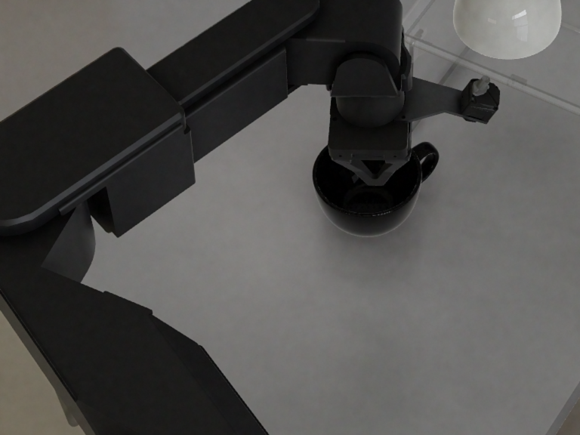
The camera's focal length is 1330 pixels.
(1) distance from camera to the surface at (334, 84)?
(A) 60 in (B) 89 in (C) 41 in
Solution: (C) 41 in
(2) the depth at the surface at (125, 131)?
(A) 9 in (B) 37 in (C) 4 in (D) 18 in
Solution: (B) 37 in
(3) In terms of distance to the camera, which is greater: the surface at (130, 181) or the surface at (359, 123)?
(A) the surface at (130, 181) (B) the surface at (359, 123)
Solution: (B) the surface at (359, 123)
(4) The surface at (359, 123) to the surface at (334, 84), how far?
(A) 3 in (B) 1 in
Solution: (A) 3 in
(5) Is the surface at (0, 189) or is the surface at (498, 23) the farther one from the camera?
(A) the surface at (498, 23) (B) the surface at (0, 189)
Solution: (A) the surface at (498, 23)
